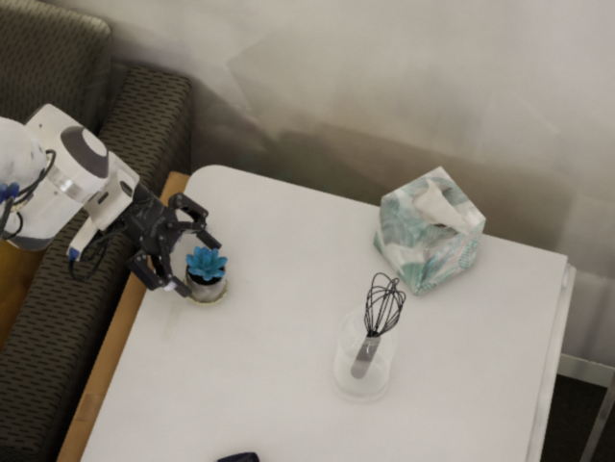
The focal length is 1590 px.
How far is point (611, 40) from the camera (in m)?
2.364
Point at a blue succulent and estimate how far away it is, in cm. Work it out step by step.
Location: (205, 286)
Edge pixels: (204, 300), (207, 248)
Span in pixels = sqrt((207 - 204)^2 + (300 - 248)^2) = 52 px
True span: about 8.0 cm
Distance from the camera = focal length * true span / span in pixels = 1590 * 8.0 / 52 = 244.6 cm
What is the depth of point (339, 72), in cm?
259.5
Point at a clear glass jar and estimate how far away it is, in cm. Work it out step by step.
Location: (361, 383)
Edge pixels: (337, 348), (391, 358)
Span in pixels = sqrt((391 - 337)^2 + (358 - 348)^2) = 55 px
True span: about 7.7 cm
Distance from the camera = focal length * true span / span in pixels = 1590 * 7.7 / 55 = 222.6 cm
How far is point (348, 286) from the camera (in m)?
2.426
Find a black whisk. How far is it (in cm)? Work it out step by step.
Location: (383, 329)
Edge pixels: (366, 302), (399, 313)
Span in pixels = sqrt((399 - 366)^2 + (313 - 302)^2) = 35 px
True span: about 4.9 cm
Distance from the camera = focal length * true span / span in pixels = 1590 * 4.9 / 35 = 222.6 cm
